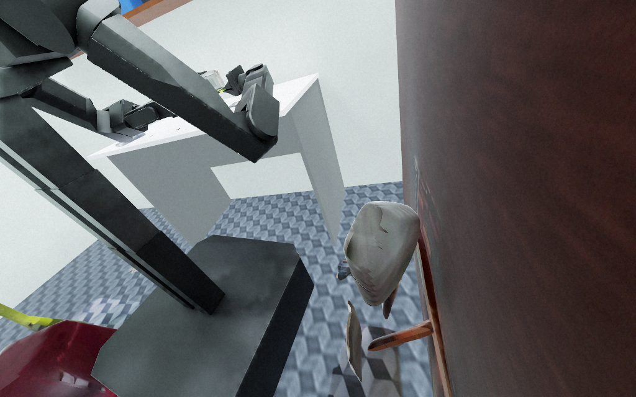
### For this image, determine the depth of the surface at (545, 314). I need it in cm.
12 cm

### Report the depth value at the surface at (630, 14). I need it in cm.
7 cm

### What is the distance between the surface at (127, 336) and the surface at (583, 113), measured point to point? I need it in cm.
118 cm

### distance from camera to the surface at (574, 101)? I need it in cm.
9 cm

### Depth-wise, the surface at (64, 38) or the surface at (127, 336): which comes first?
The surface at (64, 38)

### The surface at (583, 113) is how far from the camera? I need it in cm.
9 cm

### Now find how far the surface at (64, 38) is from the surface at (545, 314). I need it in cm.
65 cm

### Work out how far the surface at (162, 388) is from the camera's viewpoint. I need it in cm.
62 cm

